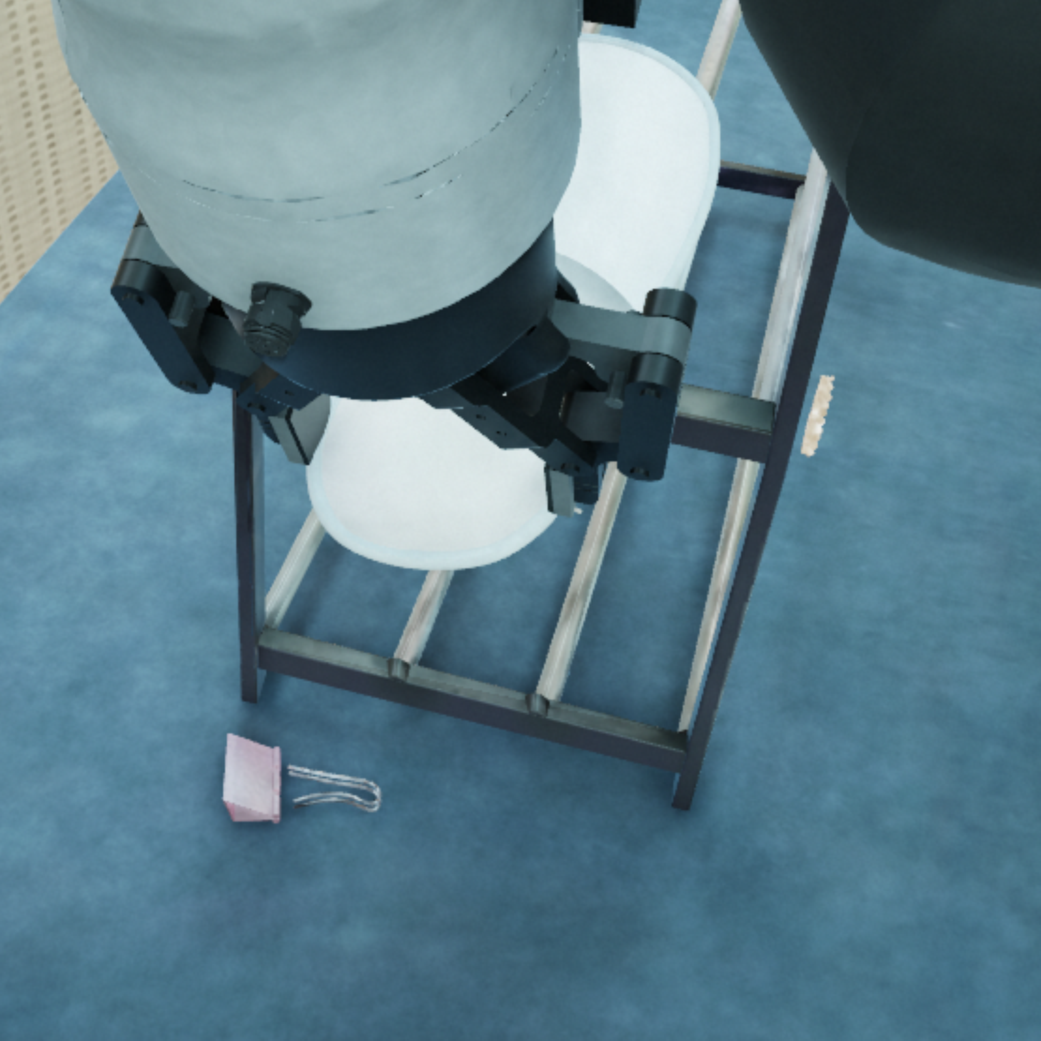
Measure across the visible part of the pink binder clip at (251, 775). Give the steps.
Physical size ≈ 3.2 cm
Edge pixels: (251, 740), (251, 821)
Size in pixels = 821 - 740 = 81 px
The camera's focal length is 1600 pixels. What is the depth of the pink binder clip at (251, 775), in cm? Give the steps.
Distance = focal length · physical size / size in pixels = 1600 · 3.2 / 81 = 63.2 cm
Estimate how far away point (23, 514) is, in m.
0.728
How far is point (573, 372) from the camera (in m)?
0.406
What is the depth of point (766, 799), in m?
0.625
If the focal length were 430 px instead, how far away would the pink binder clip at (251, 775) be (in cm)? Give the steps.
Distance = focal length · physical size / size in pixels = 430 · 3.2 / 81 = 17.0 cm
